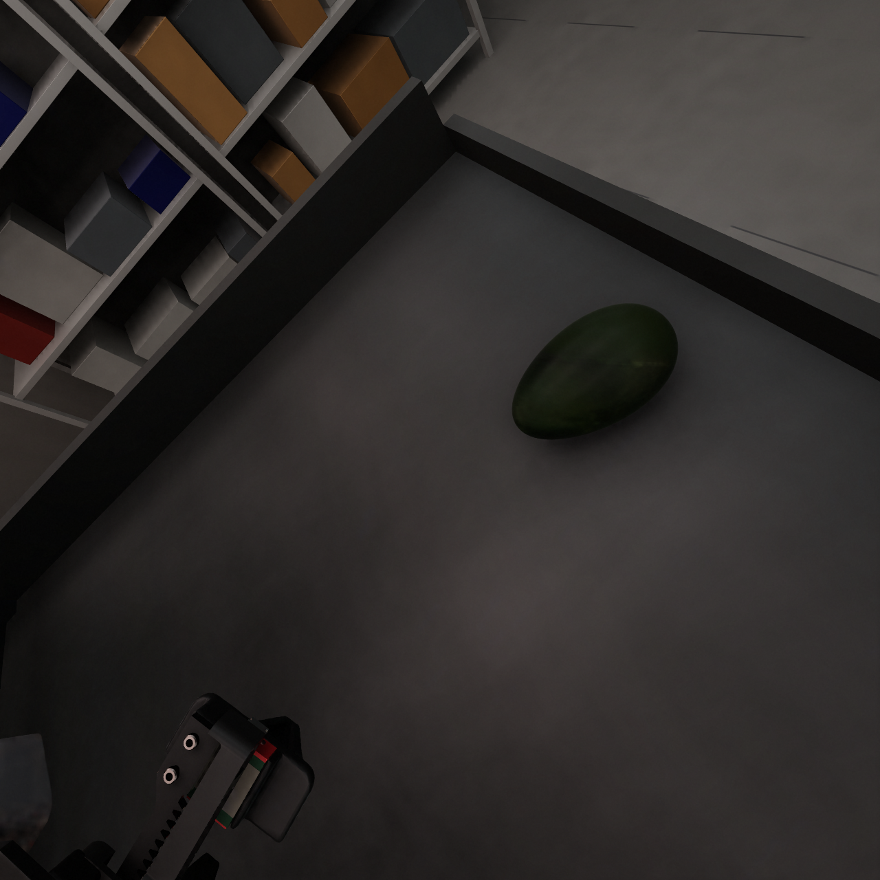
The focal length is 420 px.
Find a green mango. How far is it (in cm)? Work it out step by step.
Location: (553, 397)
Edges: (563, 329), (623, 419)
Span in the image = sqrt((623 - 563)^2 + (419 - 329)^2) = 108 px
Real span ≈ 6.2 cm
Depth = focal length * real span / span in the image = 420 * 6.2 / 108 = 24.1 cm
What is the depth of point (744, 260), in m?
0.239
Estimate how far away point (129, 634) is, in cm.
42.7
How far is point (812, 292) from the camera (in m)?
0.217
